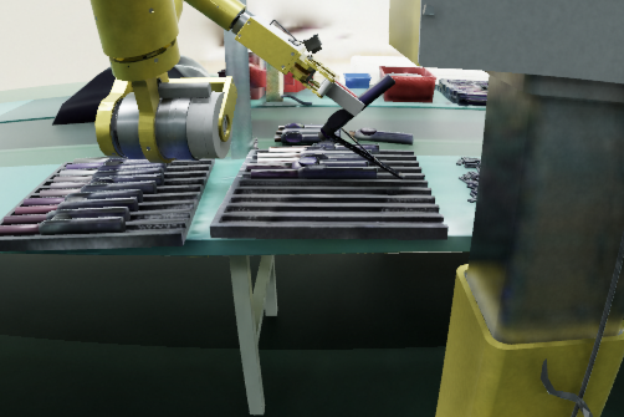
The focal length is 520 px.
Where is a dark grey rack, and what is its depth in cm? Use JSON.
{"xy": [305, 215], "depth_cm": 73.3}
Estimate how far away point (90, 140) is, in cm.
120.1
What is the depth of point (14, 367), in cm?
141.2
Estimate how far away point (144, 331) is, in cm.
166.8
